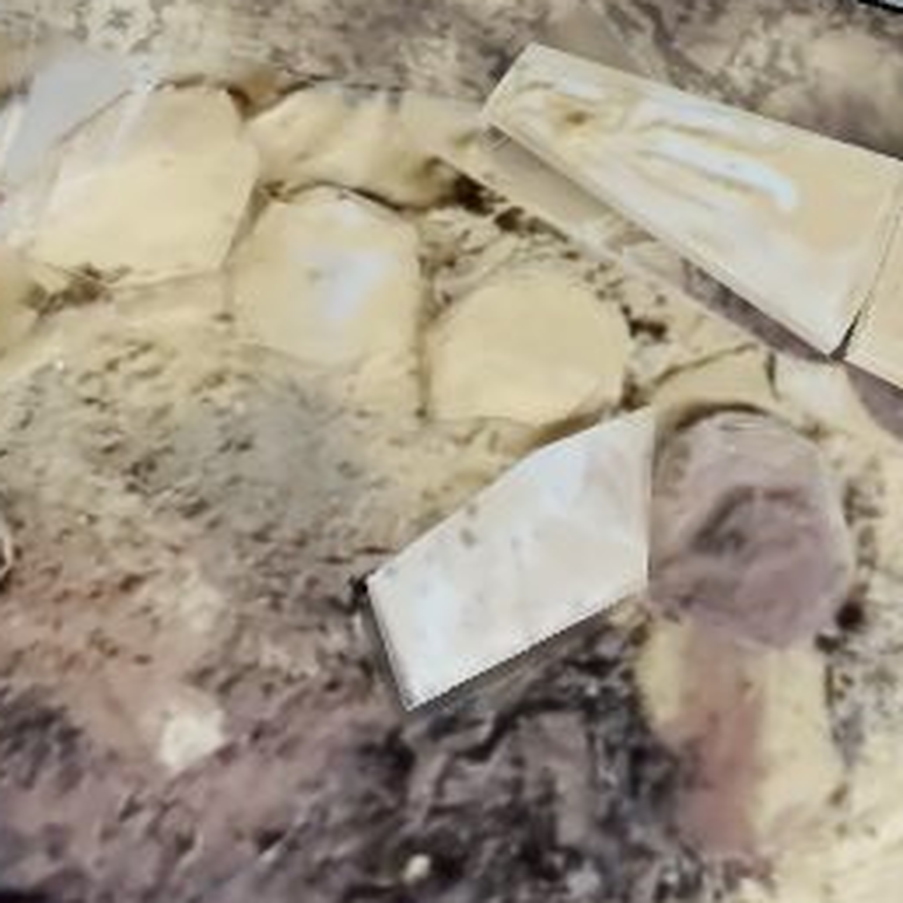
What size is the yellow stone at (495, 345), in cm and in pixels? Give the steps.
Physical size ~ 8.9 cm
Edge pixels: (424, 340), (611, 354)
Size in pixels = sqrt((611 - 424)**2 + (354 - 340)**2) = 188 px
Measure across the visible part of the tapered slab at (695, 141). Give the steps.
Physical size ~ 18.2 cm
Edge pixels: (565, 52), (878, 266)
Size in pixels = sqrt((878 - 565)**2 + (266 - 52)**2) = 379 px
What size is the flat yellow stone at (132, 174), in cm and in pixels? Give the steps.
Physical size ~ 9.4 cm
Edge pixels: (66, 148), (241, 217)
Size in pixels = sqrt((241 - 66)**2 + (217 - 148)**2) = 188 px
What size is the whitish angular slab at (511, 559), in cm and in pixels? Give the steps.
Physical size ~ 14.1 cm
Edge pixels: (381, 628), (650, 487)
Size in pixels = sqrt((650 - 381)**2 + (628 - 487)**2) = 304 px
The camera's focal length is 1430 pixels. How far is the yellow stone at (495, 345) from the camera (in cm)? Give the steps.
Depth = focal length * physical size / size in pixels = 1430 * 8.9 / 188 = 67.7 cm
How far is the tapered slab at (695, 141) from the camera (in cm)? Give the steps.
Depth = focal length * physical size / size in pixels = 1430 * 18.2 / 379 = 68.7 cm
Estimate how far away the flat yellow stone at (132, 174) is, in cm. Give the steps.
Depth = focal length * physical size / size in pixels = 1430 * 9.4 / 188 = 71.5 cm
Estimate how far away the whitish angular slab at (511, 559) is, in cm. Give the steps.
Depth = focal length * physical size / size in pixels = 1430 * 14.1 / 304 = 66.3 cm
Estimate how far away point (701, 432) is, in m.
0.666
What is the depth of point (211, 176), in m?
0.703
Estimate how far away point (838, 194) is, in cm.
68.6
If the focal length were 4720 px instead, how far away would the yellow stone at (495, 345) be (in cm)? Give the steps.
Depth = focal length * physical size / size in pixels = 4720 * 8.9 / 188 = 223.4 cm
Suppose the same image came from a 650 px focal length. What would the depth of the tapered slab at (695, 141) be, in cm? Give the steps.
Depth = focal length * physical size / size in pixels = 650 * 18.2 / 379 = 31.2 cm
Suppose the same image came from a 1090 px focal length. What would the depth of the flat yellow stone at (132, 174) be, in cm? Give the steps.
Depth = focal length * physical size / size in pixels = 1090 * 9.4 / 188 = 54.5 cm
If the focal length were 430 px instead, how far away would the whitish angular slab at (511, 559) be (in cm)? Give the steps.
Depth = focal length * physical size / size in pixels = 430 * 14.1 / 304 = 19.9 cm
